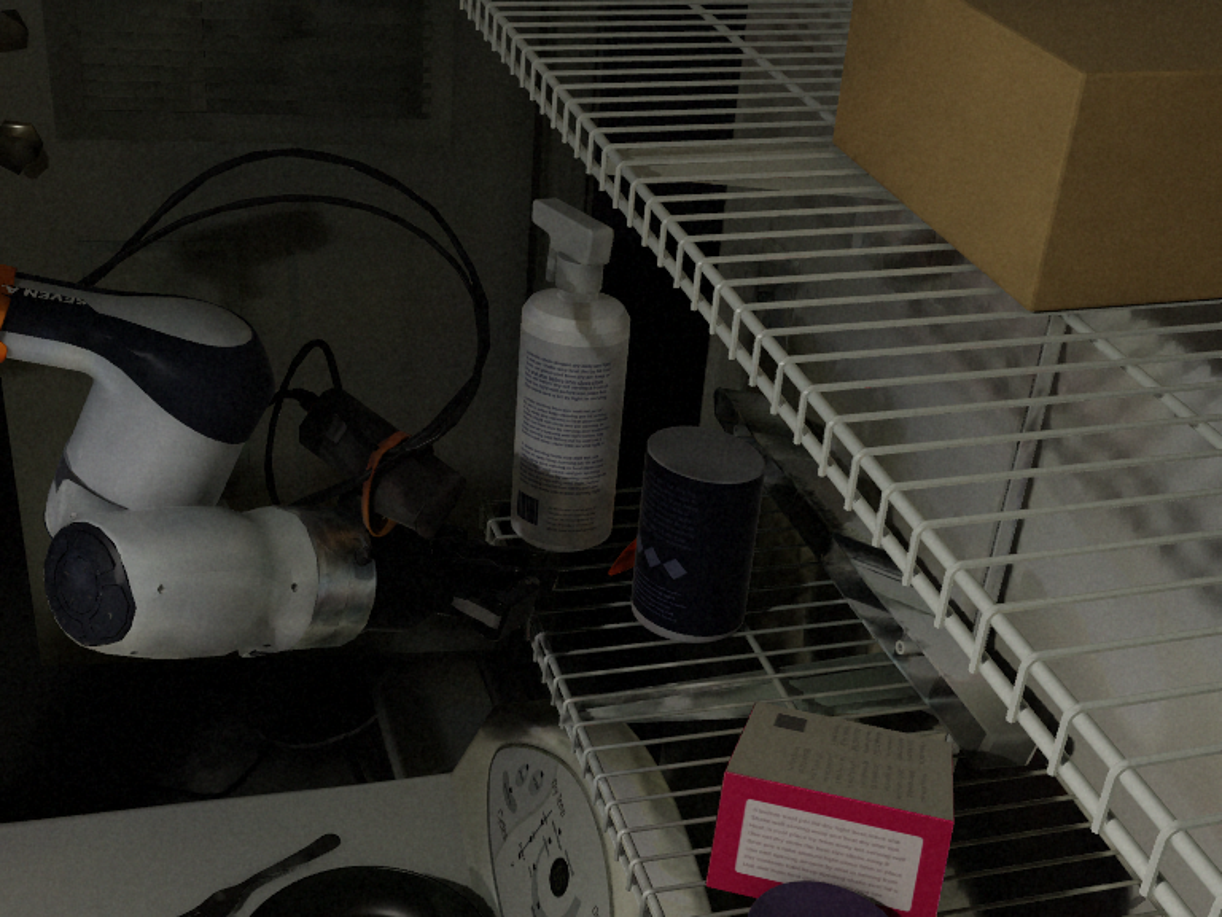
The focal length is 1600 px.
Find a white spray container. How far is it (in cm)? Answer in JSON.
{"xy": [565, 424], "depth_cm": 116.0}
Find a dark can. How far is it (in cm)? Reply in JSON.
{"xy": [700, 585], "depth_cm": 110.8}
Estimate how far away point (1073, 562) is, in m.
1.05
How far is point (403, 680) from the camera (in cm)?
273.1
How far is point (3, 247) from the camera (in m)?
2.25
